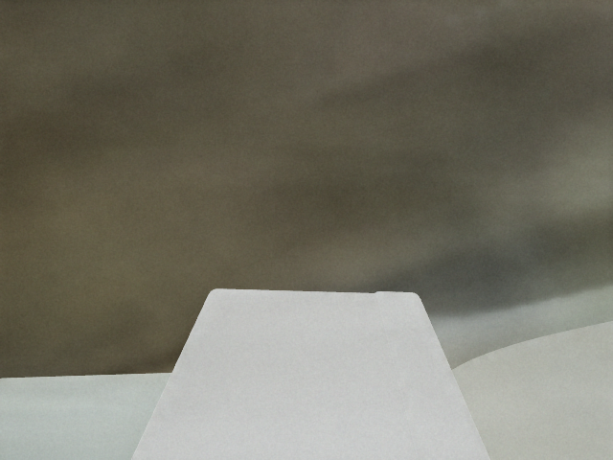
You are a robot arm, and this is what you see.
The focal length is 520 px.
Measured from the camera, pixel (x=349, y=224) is 9.2 inches away.
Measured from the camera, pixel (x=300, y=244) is 9.3 inches away.
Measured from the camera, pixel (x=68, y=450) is 5.8 inches away.
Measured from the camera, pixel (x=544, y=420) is 7.0 inches away.
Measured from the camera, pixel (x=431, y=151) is 8.8 inches away.
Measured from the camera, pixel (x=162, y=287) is 9.5 inches away.
